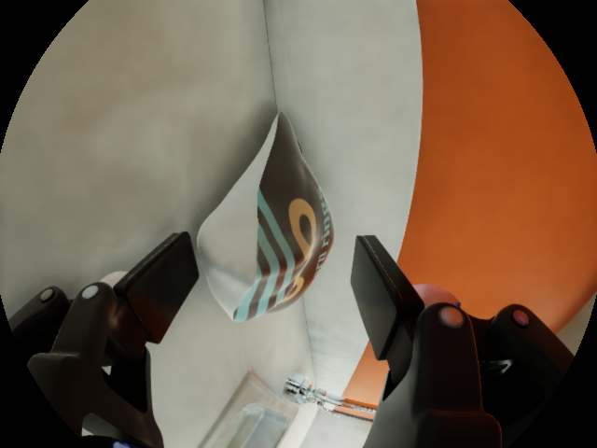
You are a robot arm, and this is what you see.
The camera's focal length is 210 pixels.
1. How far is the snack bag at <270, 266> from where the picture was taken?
5.7 cm
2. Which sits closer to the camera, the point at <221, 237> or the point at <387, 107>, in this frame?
the point at <221, 237>
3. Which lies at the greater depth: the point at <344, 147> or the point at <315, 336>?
the point at <315, 336>
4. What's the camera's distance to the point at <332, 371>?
43.4 cm
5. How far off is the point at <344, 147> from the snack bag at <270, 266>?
11.5 cm
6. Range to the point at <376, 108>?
11.6 cm
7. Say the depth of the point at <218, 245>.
6.6 cm
